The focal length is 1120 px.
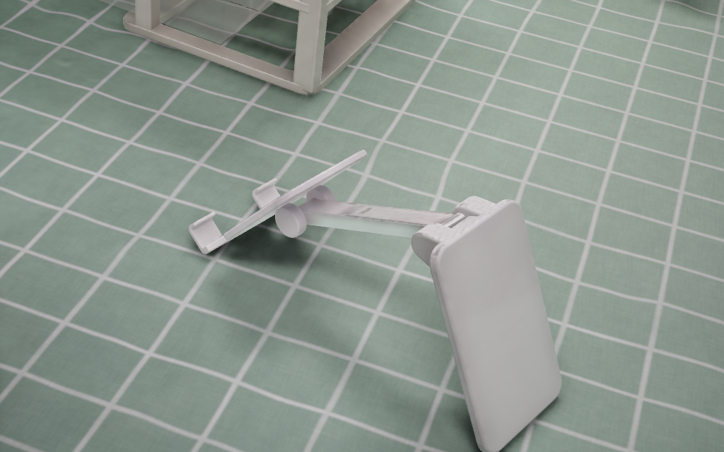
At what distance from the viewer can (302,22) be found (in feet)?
2.412

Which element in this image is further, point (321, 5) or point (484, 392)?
point (321, 5)

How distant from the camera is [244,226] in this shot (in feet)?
1.931

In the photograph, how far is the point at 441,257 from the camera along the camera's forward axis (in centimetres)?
50.2

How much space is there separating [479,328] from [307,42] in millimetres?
292

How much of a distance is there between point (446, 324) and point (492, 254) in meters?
0.042

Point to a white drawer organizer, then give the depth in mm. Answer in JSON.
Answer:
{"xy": [378, 18], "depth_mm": 850}

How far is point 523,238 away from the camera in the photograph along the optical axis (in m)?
0.544

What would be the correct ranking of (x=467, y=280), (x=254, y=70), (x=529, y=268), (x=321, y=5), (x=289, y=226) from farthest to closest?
1. (x=254, y=70)
2. (x=321, y=5)
3. (x=289, y=226)
4. (x=529, y=268)
5. (x=467, y=280)

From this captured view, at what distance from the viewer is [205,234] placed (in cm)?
63.0

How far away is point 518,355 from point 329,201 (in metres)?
0.129

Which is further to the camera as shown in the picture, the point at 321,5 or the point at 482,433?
the point at 321,5

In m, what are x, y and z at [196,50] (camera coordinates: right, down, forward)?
(-0.116, -0.123, 0.788)

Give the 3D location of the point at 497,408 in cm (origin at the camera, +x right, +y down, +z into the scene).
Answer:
(6.5, 8.7, 53.6)

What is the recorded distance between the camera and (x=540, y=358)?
0.559 meters

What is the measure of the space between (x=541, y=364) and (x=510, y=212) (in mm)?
81

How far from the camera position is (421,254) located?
521 mm

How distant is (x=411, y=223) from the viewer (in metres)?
0.538
